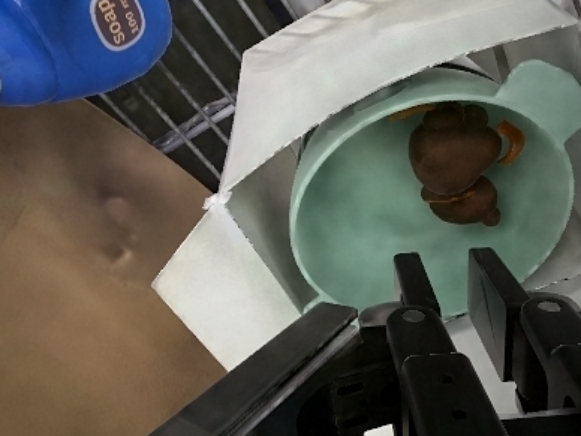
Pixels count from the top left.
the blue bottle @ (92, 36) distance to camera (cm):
25.5
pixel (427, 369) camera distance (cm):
9.6
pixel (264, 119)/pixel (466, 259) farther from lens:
pixel (466, 259)
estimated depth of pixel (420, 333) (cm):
11.5
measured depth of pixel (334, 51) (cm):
24.6
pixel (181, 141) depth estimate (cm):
36.6
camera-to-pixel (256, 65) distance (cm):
29.9
